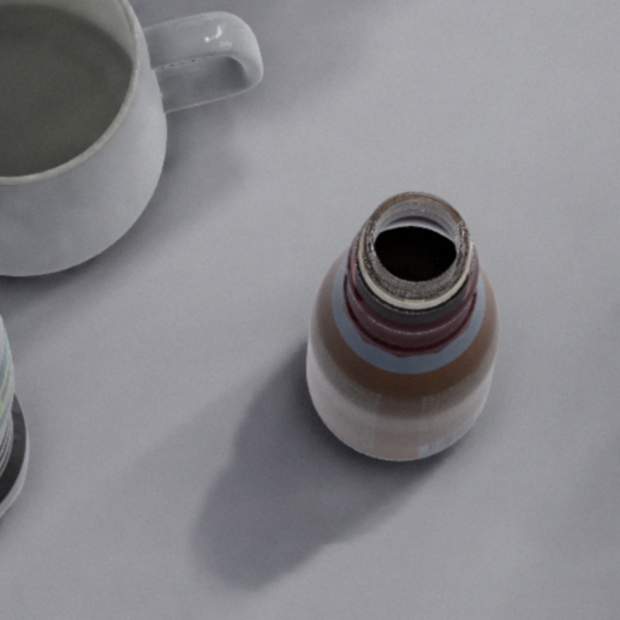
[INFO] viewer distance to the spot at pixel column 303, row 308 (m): 1.44
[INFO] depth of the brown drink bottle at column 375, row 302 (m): 1.30
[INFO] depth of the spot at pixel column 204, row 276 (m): 1.45
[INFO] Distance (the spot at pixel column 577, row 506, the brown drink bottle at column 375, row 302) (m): 0.16
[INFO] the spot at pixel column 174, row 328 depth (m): 1.44
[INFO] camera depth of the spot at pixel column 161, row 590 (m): 1.42
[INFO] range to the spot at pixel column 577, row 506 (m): 1.43
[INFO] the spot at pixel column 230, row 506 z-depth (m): 1.43
